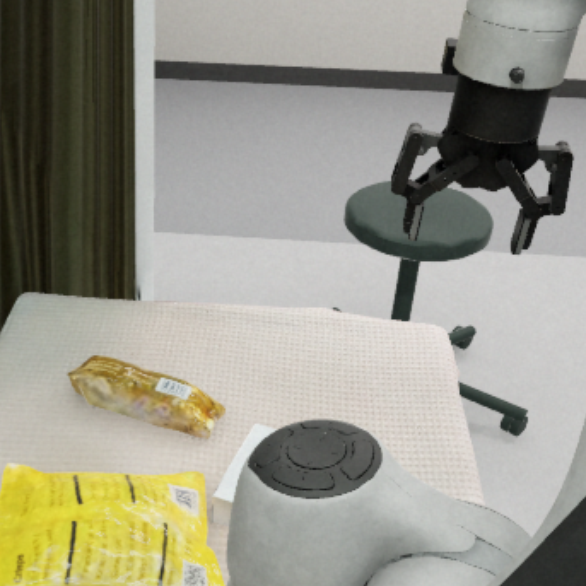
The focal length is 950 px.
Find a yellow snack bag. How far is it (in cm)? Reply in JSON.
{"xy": [142, 545], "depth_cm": 89.9}
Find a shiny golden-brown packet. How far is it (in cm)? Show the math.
Location: (134, 400)
Edge pixels: (70, 370), (218, 418)
Apparent span = sqrt((218 - 70)**2 + (418 - 370)**2) = 156 px
True span ~ 19.1 cm
Depth = focal length * true span / apparent span = 950 * 19.1 / 156 = 116.3 cm
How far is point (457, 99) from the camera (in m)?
0.790
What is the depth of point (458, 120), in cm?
79.1
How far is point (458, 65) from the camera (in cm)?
77.1
